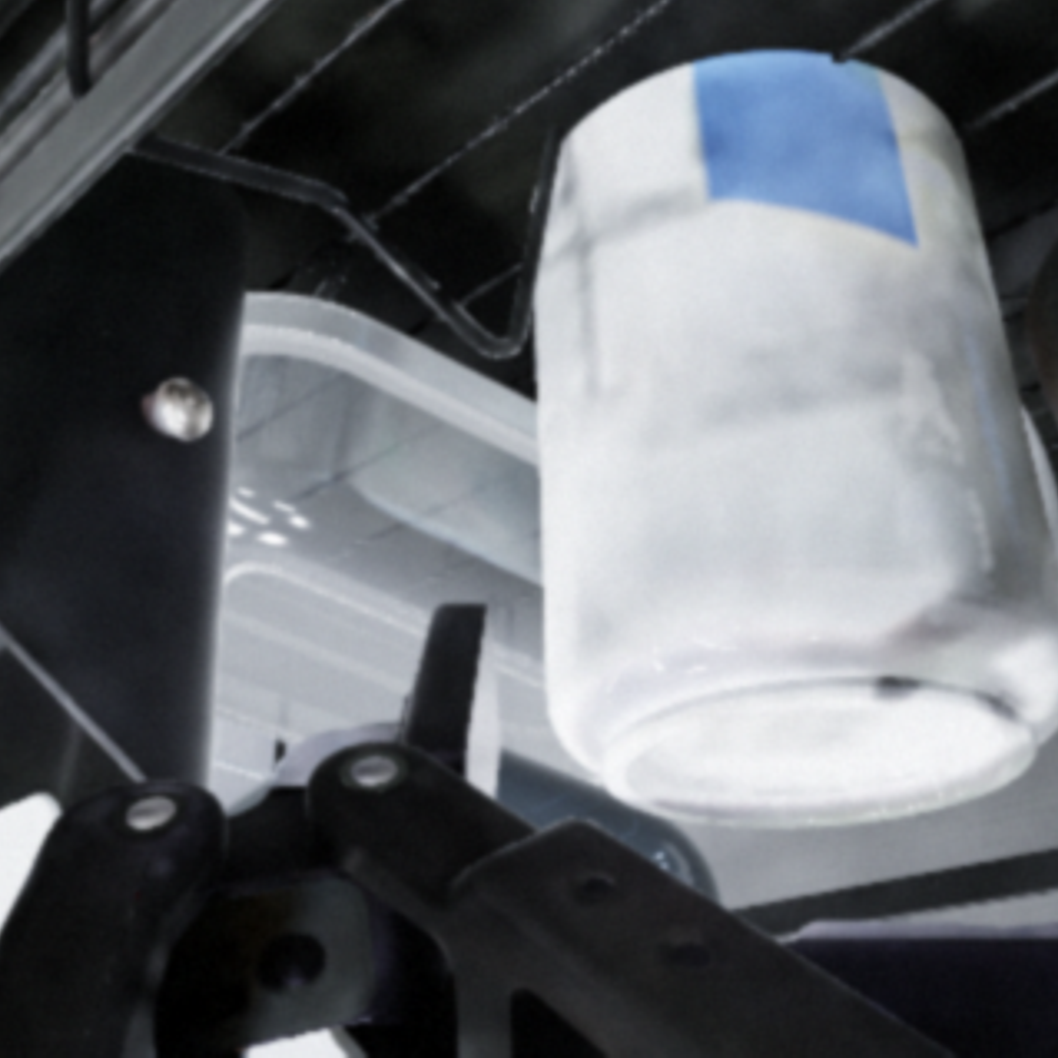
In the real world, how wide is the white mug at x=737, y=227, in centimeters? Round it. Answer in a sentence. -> Width-wise, the white mug at x=737, y=227 comes in at 7 centimeters.
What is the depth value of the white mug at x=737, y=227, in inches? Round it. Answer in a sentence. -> The z-distance from the camera to the white mug at x=737, y=227 is 7 inches.
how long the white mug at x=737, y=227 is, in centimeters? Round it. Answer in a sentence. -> Measured end to end, the white mug at x=737, y=227 is approximately 12 centimeters.
